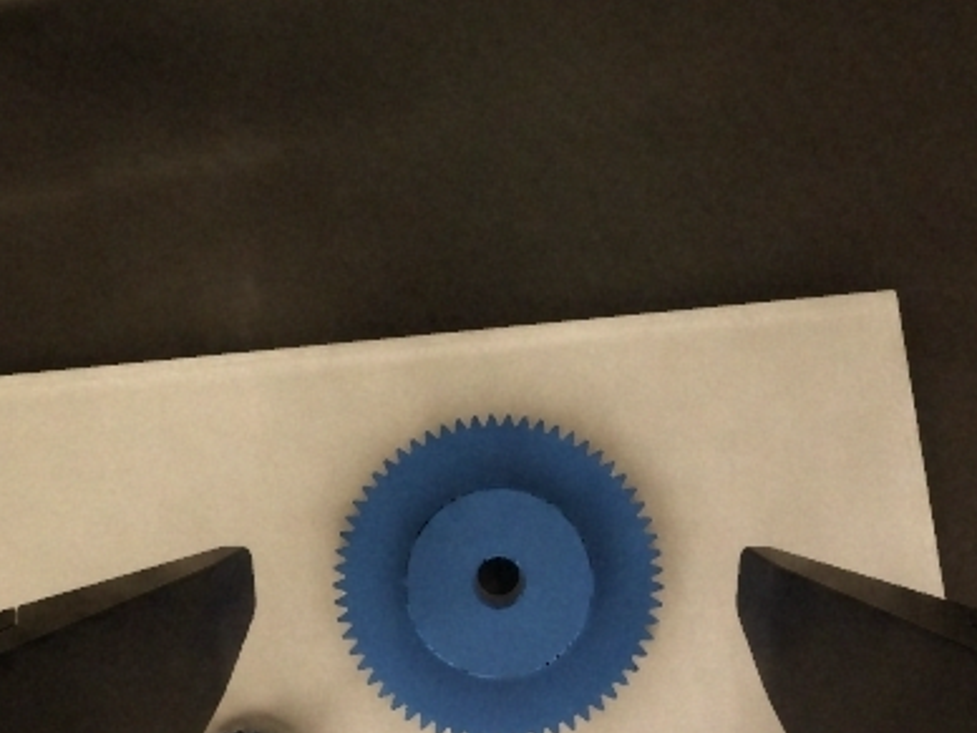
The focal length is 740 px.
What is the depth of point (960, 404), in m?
0.159
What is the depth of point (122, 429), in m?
0.151
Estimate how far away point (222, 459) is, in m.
0.150
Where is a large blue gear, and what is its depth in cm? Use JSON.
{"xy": [449, 510], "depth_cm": 12.9}
